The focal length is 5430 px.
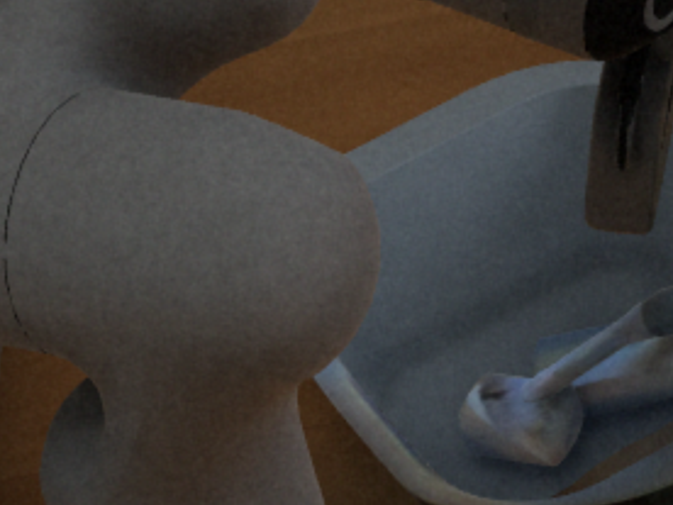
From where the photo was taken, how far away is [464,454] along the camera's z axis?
121.13 inches

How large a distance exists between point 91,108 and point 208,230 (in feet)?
0.29

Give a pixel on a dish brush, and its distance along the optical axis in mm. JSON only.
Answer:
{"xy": [542, 403], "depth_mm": 3038}

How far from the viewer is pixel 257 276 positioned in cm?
208.9

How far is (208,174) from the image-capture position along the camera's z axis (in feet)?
6.90

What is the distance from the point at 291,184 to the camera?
209.9 cm

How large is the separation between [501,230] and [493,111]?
0.238ft

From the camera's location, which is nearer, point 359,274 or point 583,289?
point 359,274

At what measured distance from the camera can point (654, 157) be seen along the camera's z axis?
2776 mm

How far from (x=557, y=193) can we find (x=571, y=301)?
0.206 ft

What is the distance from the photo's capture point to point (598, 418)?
10.081 ft

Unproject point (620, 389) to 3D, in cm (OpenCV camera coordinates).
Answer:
(15.9, 7.7, 305.2)

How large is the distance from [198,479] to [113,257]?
0.13 m

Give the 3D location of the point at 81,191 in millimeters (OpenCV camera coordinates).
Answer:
(-99, -24, 2121)

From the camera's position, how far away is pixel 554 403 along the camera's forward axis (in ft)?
9.96

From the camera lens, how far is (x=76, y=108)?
2.15m
